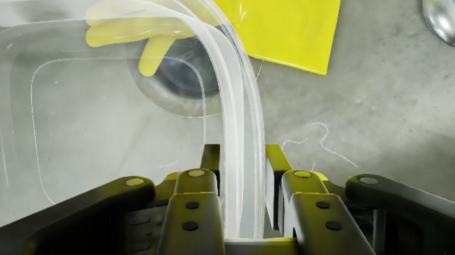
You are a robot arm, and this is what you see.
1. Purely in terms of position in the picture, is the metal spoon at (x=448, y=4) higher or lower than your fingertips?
higher
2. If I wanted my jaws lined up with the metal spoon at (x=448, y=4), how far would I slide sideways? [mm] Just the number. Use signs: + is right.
153
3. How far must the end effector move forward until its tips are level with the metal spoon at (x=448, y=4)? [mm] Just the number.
101
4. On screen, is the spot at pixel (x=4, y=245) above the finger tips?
no
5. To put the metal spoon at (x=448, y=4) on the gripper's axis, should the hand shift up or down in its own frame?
up
